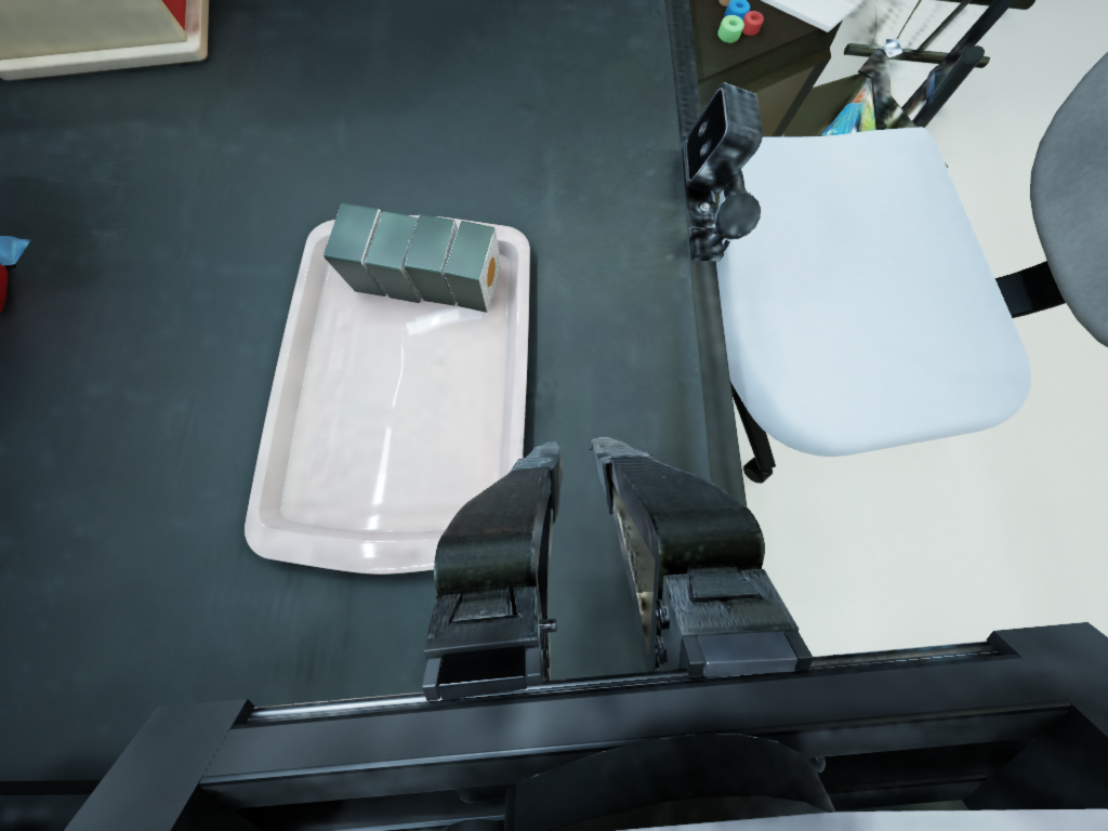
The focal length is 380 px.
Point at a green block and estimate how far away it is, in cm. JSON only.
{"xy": [429, 231], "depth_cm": 22.4}
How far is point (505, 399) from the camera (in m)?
0.237
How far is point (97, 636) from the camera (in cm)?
20.2
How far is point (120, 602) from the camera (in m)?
0.206
